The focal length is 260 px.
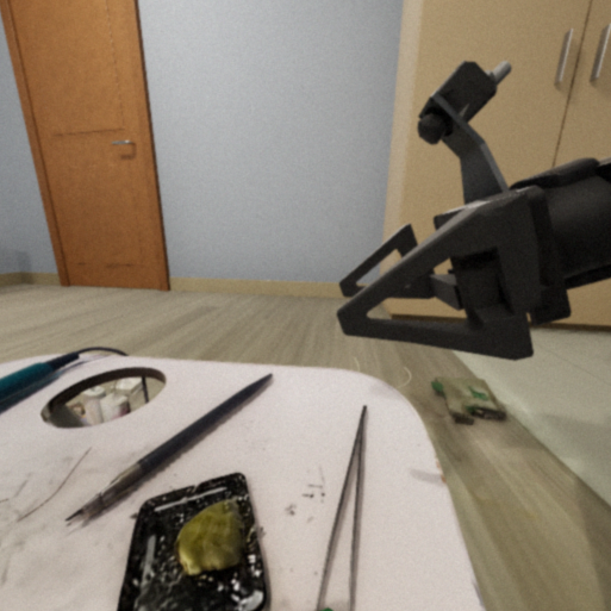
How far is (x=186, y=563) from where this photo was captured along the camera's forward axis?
94 millimetres

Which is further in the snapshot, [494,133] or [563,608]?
[494,133]

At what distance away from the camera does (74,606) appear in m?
0.086

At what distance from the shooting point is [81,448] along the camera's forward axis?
5.87 inches

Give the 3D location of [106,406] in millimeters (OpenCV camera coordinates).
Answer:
(-354, 176, 430)

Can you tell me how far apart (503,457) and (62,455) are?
0.619 metres

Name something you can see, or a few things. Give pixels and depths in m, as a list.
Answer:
- black rosin tray (220,588): 0.091 m
- black hobby knife (182,438): 0.151 m

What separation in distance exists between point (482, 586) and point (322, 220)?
1.526 meters

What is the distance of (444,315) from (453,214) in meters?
1.140

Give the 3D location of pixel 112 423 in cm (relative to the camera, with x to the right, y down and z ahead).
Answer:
(-13.6, 8.1, 17.1)

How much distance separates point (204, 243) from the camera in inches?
67.27

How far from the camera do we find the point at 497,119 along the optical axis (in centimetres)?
96.2

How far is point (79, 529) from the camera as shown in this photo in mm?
108

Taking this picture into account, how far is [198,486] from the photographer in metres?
0.126

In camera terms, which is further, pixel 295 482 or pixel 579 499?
pixel 579 499

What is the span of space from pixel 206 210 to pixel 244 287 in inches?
22.25

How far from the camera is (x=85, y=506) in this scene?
11.1 centimetres

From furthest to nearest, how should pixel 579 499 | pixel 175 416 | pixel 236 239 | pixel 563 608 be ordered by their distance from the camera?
pixel 236 239 > pixel 579 499 > pixel 563 608 > pixel 175 416
